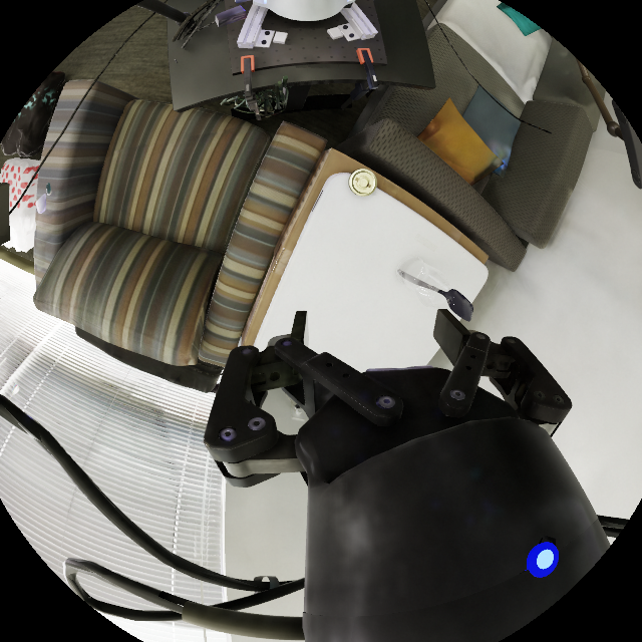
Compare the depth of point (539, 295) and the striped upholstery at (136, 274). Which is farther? point (539, 295)
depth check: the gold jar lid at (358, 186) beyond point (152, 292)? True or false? false
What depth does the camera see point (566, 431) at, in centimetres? about 44.5 centimetres
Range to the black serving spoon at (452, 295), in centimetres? about 50.2 centimetres
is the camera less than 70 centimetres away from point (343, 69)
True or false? true
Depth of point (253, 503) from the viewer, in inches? about 27.9 inches
